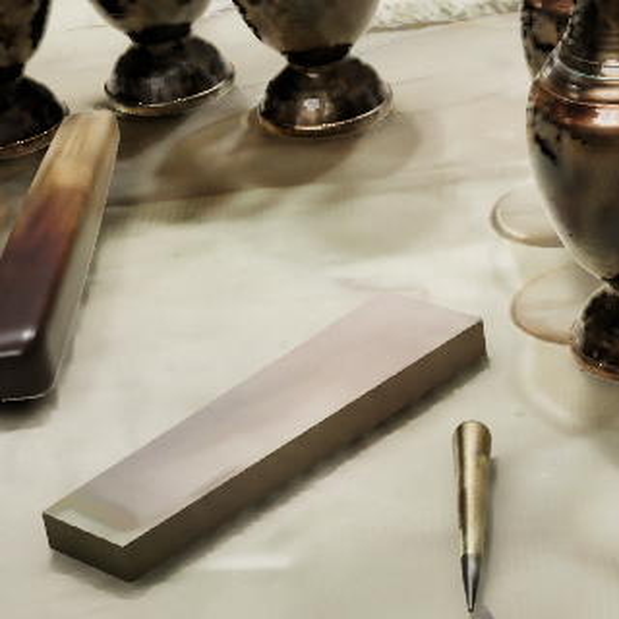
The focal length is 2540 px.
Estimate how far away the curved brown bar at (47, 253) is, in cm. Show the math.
Real size ≈ 4.5 cm
Edge pixels: (6, 242), (88, 264)
Size in pixels = √((88 - 6)² + (264 - 242)²) = 85 px
Distance = focal length · real size / size in pixels = 2540 · 4.5 / 85 = 134.5 cm
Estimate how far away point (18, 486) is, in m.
1.141
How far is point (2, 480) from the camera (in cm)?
114.7
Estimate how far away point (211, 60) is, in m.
1.494
